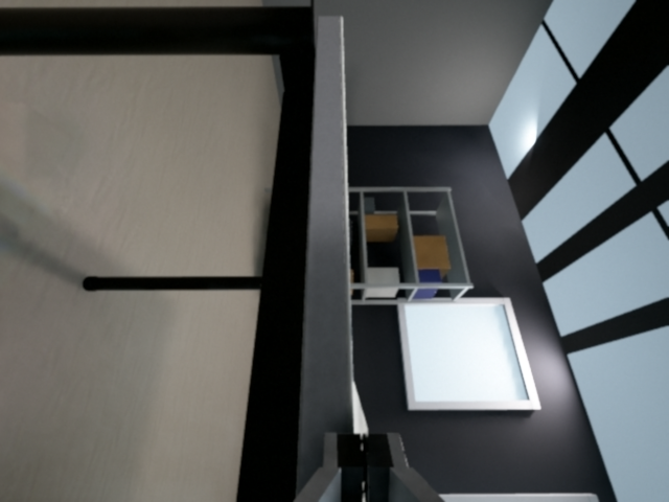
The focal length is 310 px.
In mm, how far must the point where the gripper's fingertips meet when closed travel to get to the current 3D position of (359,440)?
12

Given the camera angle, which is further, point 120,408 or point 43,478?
point 120,408

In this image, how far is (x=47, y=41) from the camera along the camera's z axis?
292 millimetres

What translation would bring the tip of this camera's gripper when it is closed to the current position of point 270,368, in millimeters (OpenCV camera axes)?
(-53, -3, 75)

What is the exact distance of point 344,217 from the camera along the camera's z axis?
0.666 ft

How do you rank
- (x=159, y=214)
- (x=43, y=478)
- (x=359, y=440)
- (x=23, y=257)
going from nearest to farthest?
(x=359, y=440)
(x=23, y=257)
(x=43, y=478)
(x=159, y=214)

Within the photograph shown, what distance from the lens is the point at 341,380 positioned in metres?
0.16

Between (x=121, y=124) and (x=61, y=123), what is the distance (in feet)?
0.78

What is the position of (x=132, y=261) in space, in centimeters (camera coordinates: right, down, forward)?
(-67.3, 3.7, 104.5)

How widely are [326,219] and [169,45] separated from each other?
24.7 centimetres

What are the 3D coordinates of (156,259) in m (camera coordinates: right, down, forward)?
(-0.673, 0.034, 1.186)

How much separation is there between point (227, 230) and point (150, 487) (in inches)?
50.96

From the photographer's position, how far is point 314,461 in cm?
14.0

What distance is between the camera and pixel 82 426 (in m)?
0.84

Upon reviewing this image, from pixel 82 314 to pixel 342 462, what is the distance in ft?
3.27

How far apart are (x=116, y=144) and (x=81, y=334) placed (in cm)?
56.6

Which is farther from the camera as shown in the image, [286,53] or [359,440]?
[286,53]

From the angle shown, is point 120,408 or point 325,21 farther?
point 120,408

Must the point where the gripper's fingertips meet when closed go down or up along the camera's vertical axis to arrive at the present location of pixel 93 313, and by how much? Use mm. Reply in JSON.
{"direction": "down", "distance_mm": 94}

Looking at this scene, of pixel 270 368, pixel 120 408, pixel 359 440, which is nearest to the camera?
pixel 359 440

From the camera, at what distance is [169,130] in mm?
1288

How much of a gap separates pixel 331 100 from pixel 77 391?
1005 mm

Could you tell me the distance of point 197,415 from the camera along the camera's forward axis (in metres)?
1.53

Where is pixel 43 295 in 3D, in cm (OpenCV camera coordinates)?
(-67.3, 10.3, 72.6)

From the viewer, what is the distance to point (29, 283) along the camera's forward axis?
0.69 m

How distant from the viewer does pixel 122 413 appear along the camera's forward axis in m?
1.00
